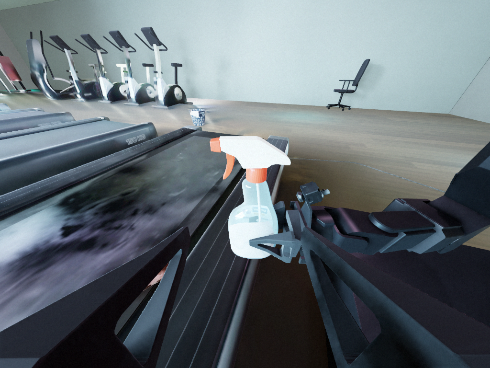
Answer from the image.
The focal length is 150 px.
Tell me how far the end effector's fingertips are from the clear spray bottle seen at <260, 224>. In millimetres, please. Leave out the unit. 150
Q: how far are the fingertips from the spot at pixel <247, 138>? In millimetres, please. Leave out the unit. 128
how far till the fingertips are even with the spot at pixel <264, 255>
In millimetres, please. Leave out the unit. 119
How far ahead of the fingertips is the spot at pixel <434, 235>, measured along the gripper's pointing direction? In millimetres, please. Leave out the unit. 138
